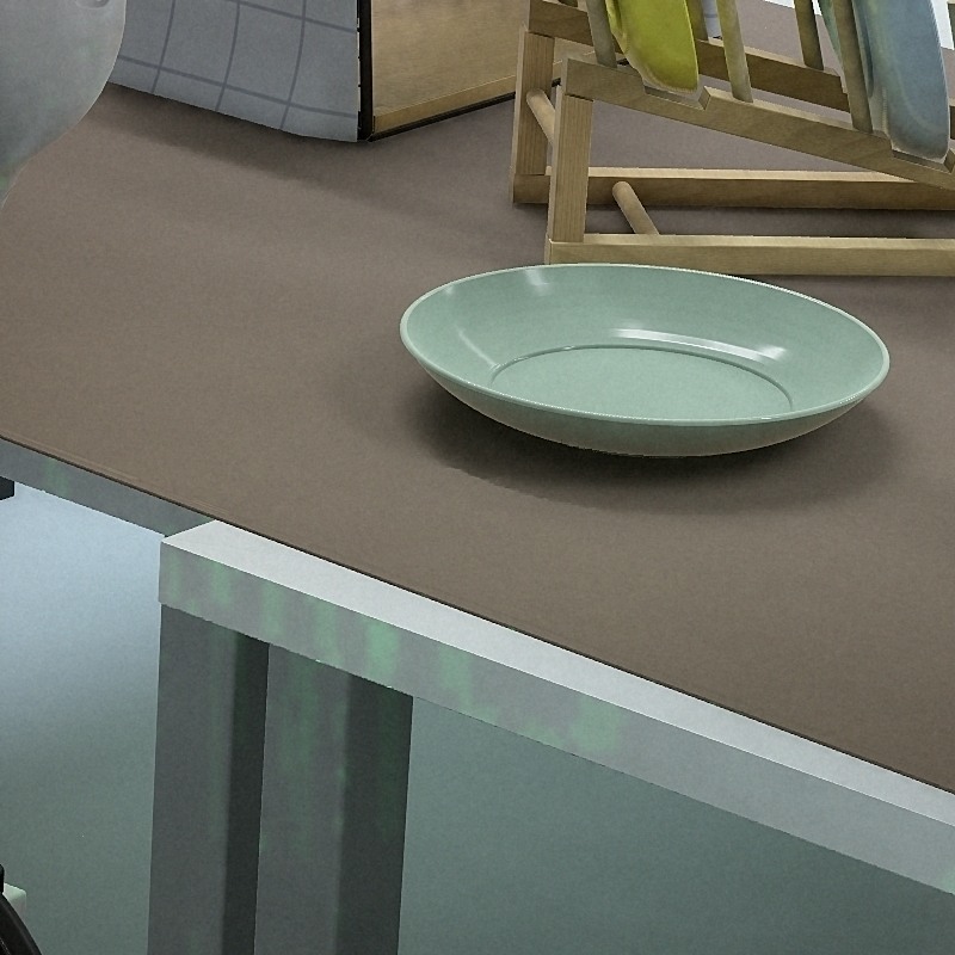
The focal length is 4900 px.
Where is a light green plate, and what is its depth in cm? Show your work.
Pixel: (677, 343)
Opposite edges: (405, 346), (885, 376)
Size in the image = √((885 − 405)² + (376 − 346)²) = 481 px
True size ≈ 19.2 cm
Depth = focal length × true size / size in the image = 4900 × 19.2 / 481 = 195.6 cm
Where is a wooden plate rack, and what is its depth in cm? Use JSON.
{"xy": [531, 180], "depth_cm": 223.0}
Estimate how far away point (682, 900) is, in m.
3.336
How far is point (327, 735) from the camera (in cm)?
181.8
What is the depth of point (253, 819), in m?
1.951
